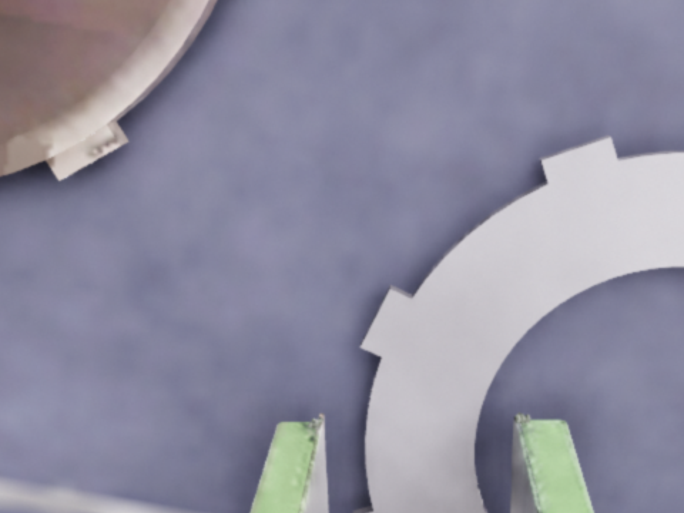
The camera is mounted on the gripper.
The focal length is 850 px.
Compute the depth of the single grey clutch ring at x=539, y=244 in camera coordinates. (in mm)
130 mm
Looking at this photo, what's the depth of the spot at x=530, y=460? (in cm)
11.8 cm
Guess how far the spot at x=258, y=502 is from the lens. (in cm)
11.1 cm
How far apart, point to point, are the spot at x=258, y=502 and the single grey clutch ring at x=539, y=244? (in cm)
5.6 cm
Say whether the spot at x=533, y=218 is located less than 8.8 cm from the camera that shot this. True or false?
false
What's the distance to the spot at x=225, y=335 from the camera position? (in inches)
5.6 in
